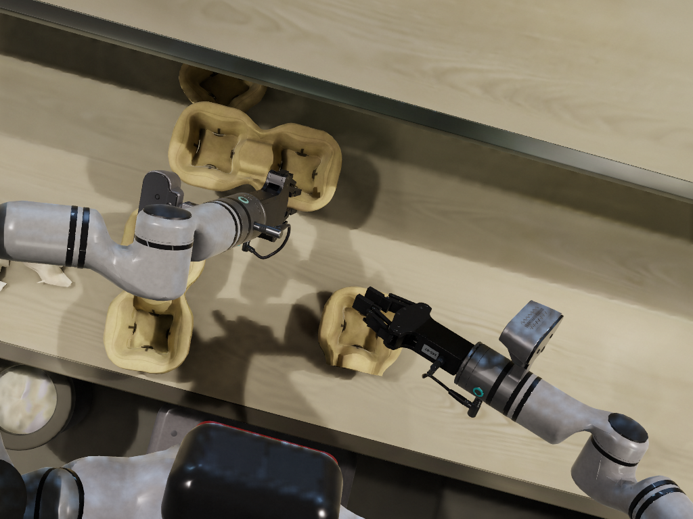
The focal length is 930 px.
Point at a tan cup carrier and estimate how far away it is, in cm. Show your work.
Location: (207, 120)
Opposite edges: (171, 136), (338, 178)
Span in pixels = √((338 - 171)² + (178 - 136)²) = 172 px
Real span ≈ 22.1 cm
Depth = focal length · real span / span in pixels = 930 · 22.1 / 172 = 119.5 cm
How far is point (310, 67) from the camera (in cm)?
103.7
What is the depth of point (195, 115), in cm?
121.3
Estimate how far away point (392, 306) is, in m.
1.121
